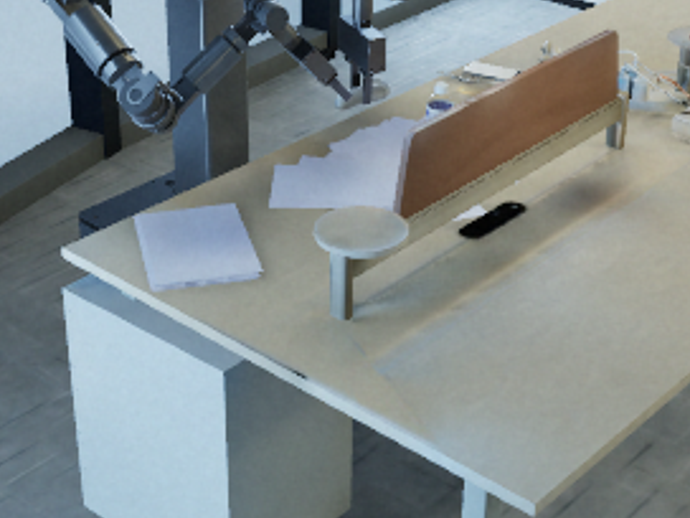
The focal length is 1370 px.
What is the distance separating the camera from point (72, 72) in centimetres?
481.5

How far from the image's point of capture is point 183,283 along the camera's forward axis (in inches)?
106.84

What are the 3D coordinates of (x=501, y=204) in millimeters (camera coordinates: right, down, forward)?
(343, -120, 3017)

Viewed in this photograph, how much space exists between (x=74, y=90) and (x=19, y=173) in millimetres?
421

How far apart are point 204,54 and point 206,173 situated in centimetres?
71.2

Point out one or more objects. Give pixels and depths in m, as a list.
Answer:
- white paper sheet [171, 242]: 2.834 m

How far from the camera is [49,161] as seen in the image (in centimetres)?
468.5

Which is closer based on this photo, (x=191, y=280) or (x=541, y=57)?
(x=191, y=280)

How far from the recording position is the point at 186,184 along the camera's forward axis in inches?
142.81

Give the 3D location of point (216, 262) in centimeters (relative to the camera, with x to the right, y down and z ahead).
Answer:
(-25.7, 0.7, 276.6)

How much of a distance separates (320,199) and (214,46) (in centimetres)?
41.5

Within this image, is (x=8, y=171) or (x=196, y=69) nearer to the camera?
(x=196, y=69)

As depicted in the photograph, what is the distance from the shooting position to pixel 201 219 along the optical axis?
2.92m

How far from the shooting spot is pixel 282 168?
316.1 cm

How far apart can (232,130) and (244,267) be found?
34.41 inches

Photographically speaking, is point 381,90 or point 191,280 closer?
point 191,280

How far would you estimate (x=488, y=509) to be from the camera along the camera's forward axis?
7.709 ft

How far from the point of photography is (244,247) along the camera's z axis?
111.10 inches
